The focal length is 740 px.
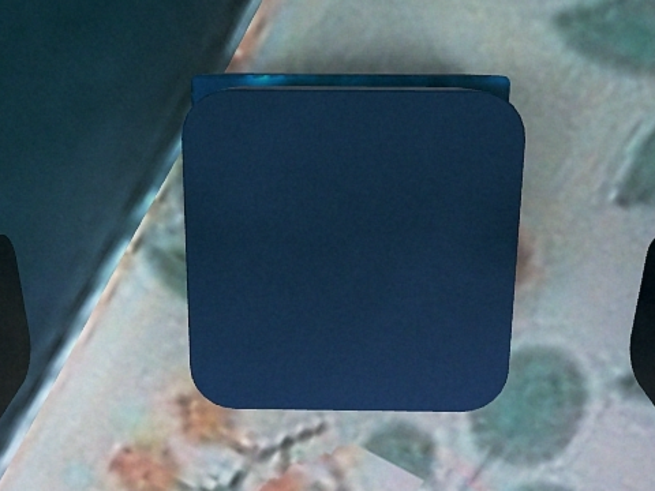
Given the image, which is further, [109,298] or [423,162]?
[109,298]

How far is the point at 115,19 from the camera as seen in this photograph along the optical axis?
7.05 inches

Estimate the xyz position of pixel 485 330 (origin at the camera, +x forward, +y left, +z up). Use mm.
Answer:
(132, -28, -15)

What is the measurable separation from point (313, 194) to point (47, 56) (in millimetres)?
95

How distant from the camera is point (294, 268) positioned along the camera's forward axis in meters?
0.129

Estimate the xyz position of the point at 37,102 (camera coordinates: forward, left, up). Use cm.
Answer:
(18.4, 7.3, 3.6)

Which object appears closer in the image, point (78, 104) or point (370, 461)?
point (78, 104)

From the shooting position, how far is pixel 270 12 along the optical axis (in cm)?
17.8

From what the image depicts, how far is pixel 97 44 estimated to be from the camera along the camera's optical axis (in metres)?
0.180

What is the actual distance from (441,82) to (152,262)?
0.092 metres

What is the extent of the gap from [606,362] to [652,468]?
3.5 cm

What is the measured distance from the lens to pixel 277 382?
0.134 m

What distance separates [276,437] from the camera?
204 millimetres

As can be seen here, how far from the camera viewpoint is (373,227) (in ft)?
0.419

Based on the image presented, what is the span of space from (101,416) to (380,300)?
0.109 m

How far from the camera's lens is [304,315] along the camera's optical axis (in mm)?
131

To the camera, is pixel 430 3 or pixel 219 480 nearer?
pixel 430 3
